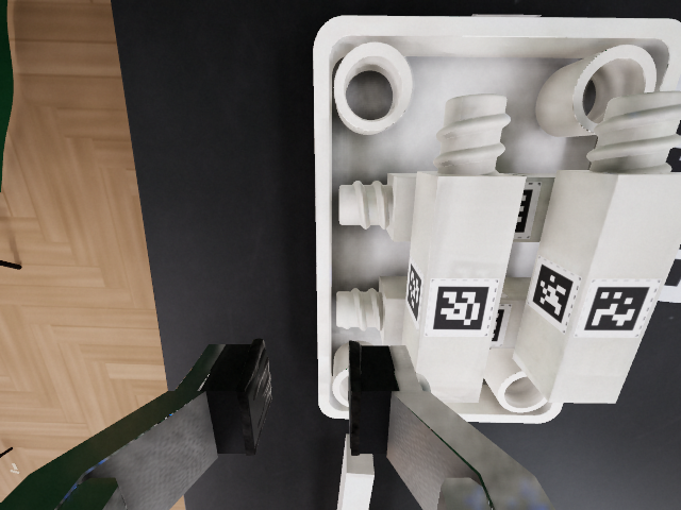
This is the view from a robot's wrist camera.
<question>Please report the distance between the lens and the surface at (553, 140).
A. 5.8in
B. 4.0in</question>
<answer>A</answer>
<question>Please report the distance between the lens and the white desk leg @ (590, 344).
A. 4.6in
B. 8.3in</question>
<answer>A</answer>
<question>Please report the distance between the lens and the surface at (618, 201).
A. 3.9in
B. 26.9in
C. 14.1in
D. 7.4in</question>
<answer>A</answer>
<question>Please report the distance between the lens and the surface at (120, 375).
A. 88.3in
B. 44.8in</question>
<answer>B</answer>
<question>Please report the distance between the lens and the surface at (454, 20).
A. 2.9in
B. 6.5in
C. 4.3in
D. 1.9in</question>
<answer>C</answer>
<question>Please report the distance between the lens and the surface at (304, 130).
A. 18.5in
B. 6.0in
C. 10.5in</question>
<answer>B</answer>
